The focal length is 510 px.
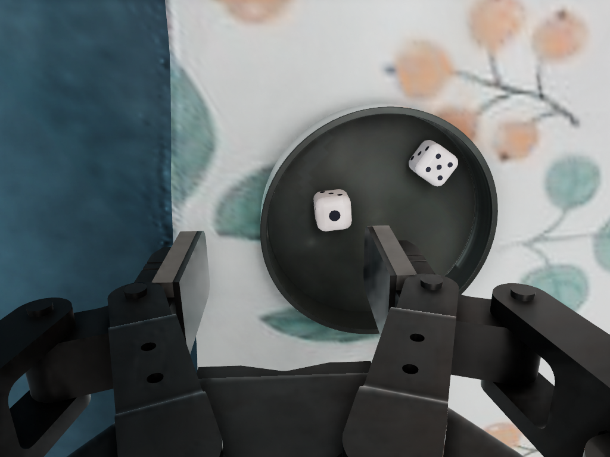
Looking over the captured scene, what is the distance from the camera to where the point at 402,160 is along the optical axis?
180 millimetres

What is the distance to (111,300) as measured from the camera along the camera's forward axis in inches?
4.33

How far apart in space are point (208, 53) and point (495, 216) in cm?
11.2

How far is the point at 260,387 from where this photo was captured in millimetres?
84

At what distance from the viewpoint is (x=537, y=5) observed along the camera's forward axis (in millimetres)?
170

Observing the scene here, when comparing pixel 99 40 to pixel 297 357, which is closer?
pixel 99 40

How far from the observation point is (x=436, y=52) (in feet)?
0.563

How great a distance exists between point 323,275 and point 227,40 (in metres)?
0.089

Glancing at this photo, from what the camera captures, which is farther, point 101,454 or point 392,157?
point 392,157

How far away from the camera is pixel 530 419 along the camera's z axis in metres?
0.102

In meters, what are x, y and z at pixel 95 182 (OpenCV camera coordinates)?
(-0.072, -0.016, 0.175)

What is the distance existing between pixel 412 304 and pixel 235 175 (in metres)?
0.093

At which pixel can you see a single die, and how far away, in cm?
(336,218), 17.2 cm

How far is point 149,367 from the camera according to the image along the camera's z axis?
0.261 feet

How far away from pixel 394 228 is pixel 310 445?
4.94 inches

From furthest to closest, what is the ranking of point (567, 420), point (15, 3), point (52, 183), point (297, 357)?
point (297, 357) → point (52, 183) → point (15, 3) → point (567, 420)

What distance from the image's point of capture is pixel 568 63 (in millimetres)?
178

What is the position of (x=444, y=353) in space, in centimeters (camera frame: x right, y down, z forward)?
(2.3, 2.0, 8.2)
